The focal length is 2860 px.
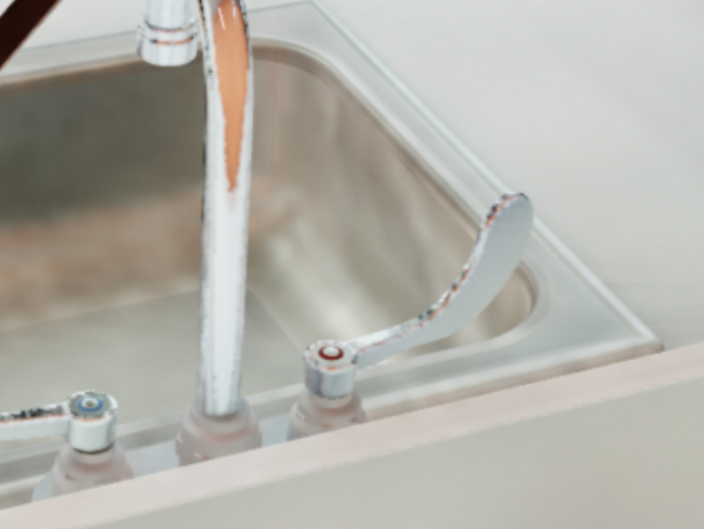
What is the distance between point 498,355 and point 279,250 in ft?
0.945

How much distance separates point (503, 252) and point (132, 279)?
370mm

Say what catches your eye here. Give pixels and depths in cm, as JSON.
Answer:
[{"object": "faucet handle", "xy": [89, 416], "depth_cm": 108.8}]

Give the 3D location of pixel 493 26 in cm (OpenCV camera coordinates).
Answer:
(7.6, -12.7, 152.5)

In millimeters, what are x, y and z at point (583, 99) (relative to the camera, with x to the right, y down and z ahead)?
(119, -85, 1462)

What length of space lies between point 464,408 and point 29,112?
1.561 ft

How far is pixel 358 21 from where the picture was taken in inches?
59.89

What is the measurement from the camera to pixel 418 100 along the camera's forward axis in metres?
1.442

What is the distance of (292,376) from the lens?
1.434 meters

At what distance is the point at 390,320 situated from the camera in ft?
4.724

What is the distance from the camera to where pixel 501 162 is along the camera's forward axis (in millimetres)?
1403

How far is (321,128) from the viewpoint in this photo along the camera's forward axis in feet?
4.880

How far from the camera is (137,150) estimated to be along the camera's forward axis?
4.895 ft

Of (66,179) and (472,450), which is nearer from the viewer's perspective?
(472,450)

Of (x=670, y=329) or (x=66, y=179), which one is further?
(x=66, y=179)

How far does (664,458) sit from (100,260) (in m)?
0.486

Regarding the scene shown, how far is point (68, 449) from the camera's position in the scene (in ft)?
3.624

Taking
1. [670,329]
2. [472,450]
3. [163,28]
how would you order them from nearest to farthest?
[472,450] → [163,28] → [670,329]
